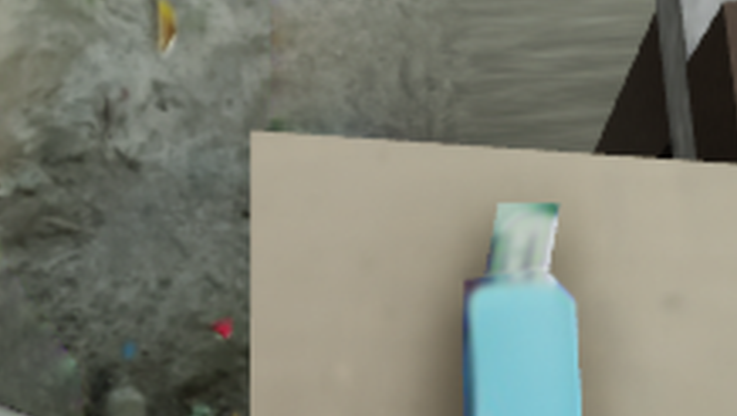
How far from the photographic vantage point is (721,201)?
12.5 centimetres

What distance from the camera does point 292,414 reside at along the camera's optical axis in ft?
0.413

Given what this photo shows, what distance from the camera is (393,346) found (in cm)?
12.7

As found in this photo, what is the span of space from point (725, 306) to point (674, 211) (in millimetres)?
19

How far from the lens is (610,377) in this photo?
120mm

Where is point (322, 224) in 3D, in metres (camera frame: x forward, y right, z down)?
(0.135, -0.007, 0.004)

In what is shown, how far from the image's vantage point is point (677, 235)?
0.125m

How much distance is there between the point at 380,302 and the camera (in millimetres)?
129

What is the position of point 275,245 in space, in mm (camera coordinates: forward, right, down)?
(135, -16, 7)

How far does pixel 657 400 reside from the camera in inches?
4.62

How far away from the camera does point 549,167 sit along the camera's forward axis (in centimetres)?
13.2

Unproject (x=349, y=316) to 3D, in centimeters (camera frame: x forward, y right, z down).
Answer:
(12.9, -0.3, 1.9)

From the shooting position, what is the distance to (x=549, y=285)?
11.6 cm
